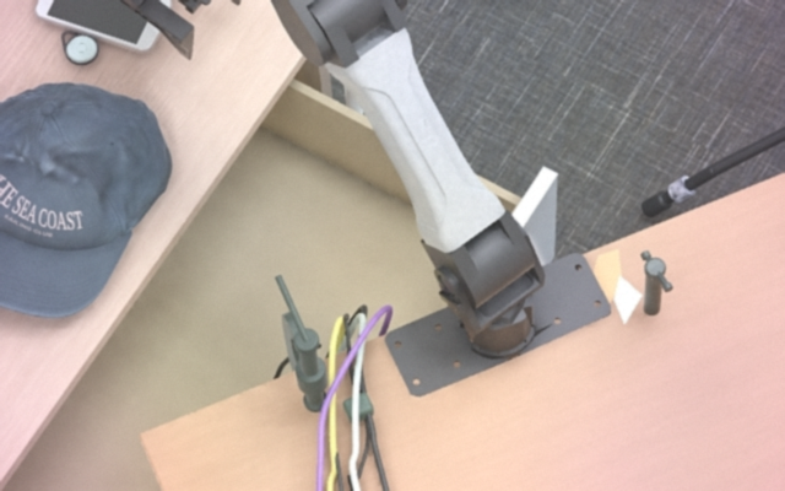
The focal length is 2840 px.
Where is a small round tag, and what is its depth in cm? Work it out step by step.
Pixel: (84, 47)
Opposite edges: (62, 47), (99, 47)
Span in the image = 99 - 62 = 37 px
Actual span ≈ 3.6 cm
Depth = focal length * actual span / span in the image = 2840 * 3.6 / 37 = 276.3 cm
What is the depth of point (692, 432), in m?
2.51
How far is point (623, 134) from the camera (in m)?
3.52
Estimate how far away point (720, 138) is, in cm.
350.9
